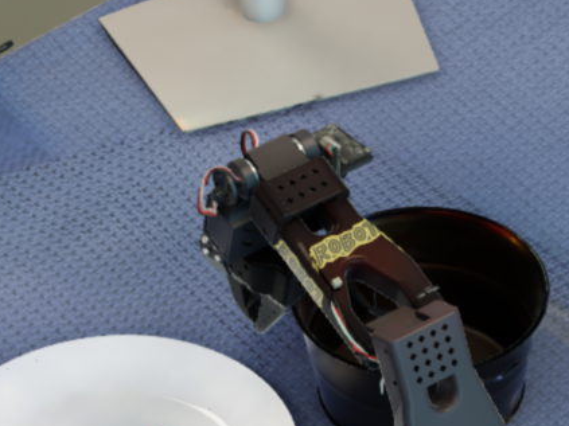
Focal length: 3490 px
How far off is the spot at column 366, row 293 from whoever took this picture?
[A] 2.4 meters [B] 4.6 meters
[A] 2.4 meters
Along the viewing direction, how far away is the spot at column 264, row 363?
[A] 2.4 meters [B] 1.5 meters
[A] 2.4 meters
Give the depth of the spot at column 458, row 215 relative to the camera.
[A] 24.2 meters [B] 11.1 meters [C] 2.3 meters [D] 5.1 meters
[C] 2.3 meters
